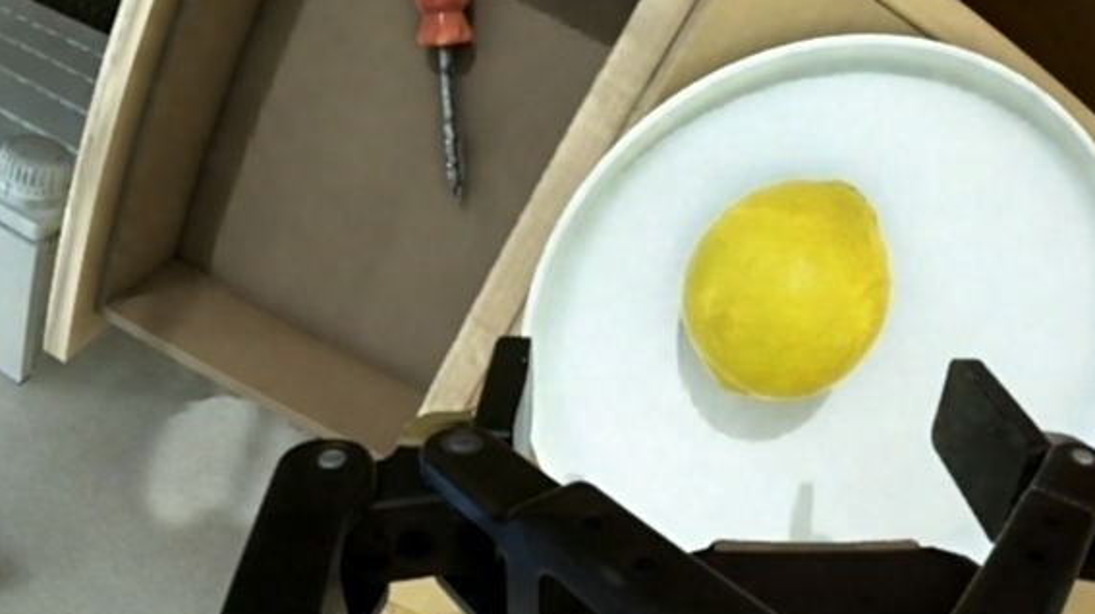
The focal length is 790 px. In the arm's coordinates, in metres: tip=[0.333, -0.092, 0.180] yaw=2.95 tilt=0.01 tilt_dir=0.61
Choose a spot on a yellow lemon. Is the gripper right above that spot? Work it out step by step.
Yellow lemon: pixel (814, 292)
Going straight down, the gripper lands at: (693, 205)
Error right in the picture ≈ 0.031 m
Error up in the picture ≈ -0.005 m
Picture right, in the arm's axes = (cos(yaw), sin(yaw)) = (cos(2.95), sin(2.95)) = (-0.982, 0.190)
Picture up, in the arm's axes = (-sin(yaw), cos(yaw)) = (-0.190, -0.982)
Move = error right × picture right + error up × picture up = 0.031 × (-0.982, 0.190) + (-0.005) × (-0.190, -0.982) = (-0.029, 0.011) m
Target = tip + move = (0.333, -0.092) + (-0.029, 0.011) = (0.304, -0.081) m
Distance to move = √((-0.029)² + 0.011²) = 0.031 m
Lined up (within 0.02 m)? 0.031 ≥ 0.02, so no
